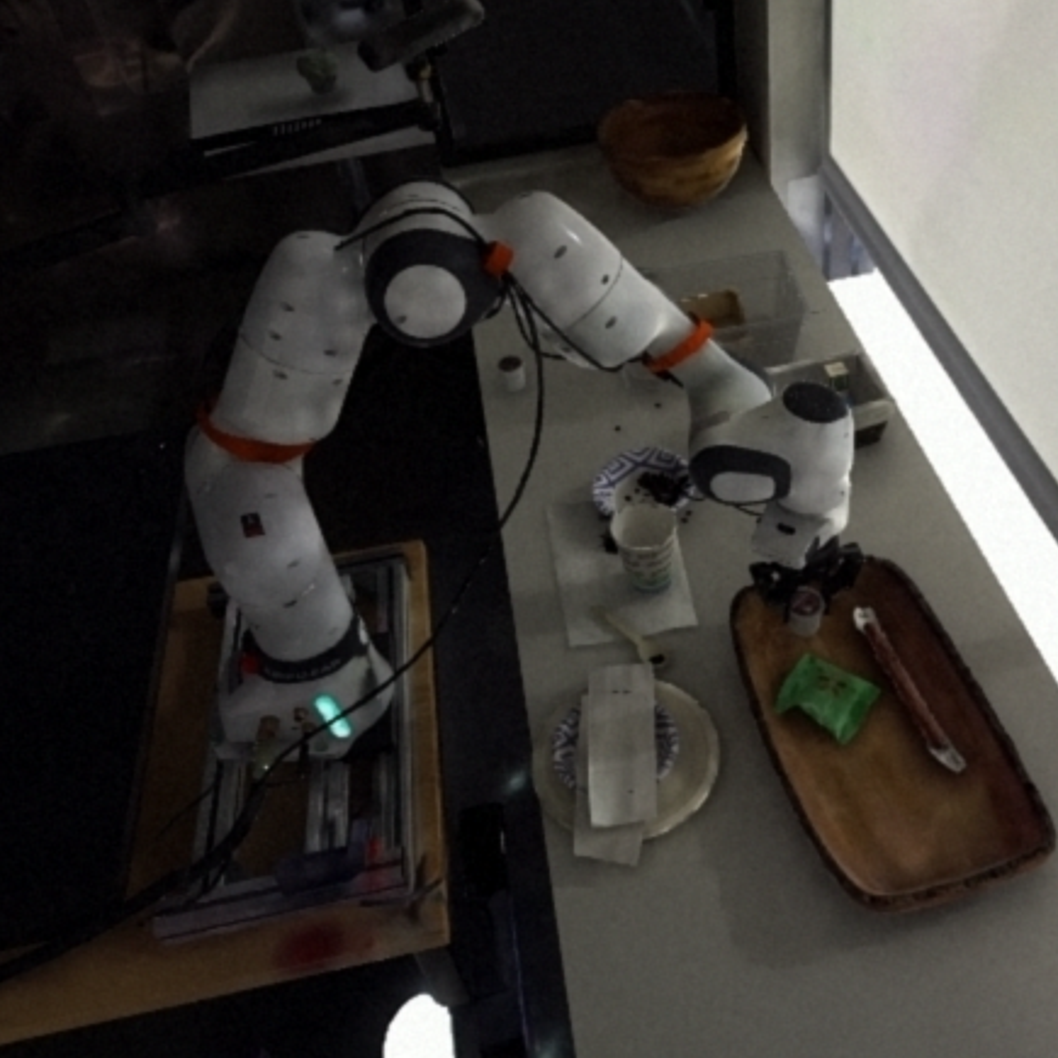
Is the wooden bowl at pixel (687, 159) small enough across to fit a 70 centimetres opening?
yes

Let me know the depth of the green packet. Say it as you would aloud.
one hundred thirty-two centimetres

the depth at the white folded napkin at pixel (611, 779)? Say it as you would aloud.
one hundred twenty-seven centimetres

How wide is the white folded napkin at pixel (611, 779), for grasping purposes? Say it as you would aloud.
eight centimetres

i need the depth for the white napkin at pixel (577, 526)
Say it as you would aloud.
one hundred sixty-three centimetres

